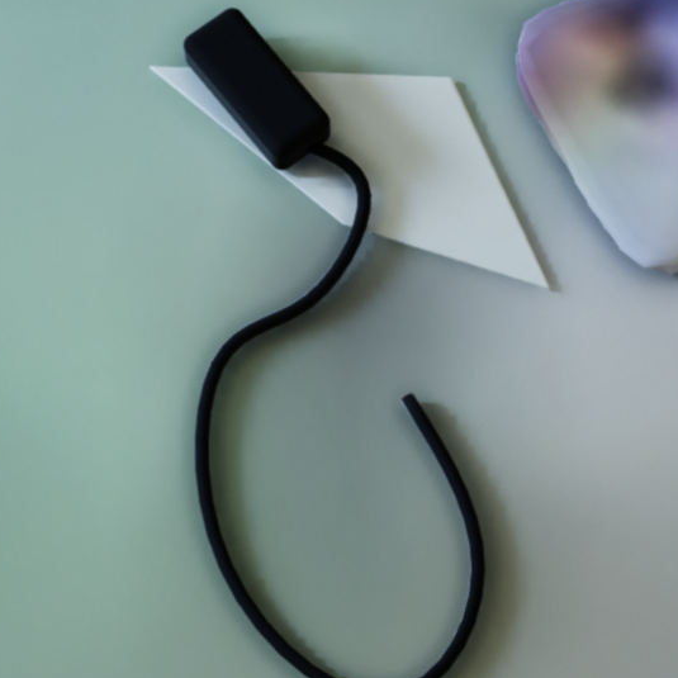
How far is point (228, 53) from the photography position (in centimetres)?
172.6

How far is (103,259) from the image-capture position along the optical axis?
5.632 ft

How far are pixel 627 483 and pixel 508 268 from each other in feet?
0.35

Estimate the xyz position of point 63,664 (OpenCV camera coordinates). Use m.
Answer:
(-0.112, 0.133, 1.652)

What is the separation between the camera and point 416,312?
171.2 cm

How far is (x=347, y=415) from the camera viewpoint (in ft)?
5.56

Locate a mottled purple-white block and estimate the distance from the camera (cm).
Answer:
(635, 86), 173.5 cm

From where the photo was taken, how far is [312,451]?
1.69 meters

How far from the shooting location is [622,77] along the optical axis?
173.7 centimetres

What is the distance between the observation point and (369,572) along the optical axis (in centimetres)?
167.0

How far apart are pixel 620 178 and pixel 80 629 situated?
29.9cm

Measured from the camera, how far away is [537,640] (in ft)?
5.45

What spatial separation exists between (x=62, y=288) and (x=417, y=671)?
0.22 meters

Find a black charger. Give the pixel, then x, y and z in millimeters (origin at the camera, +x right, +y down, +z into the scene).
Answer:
[252,102], at (-36, -100, 1718)

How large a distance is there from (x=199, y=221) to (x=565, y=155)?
0.16m

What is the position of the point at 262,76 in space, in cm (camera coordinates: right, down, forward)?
(-3.2, -11.1, 172.2)
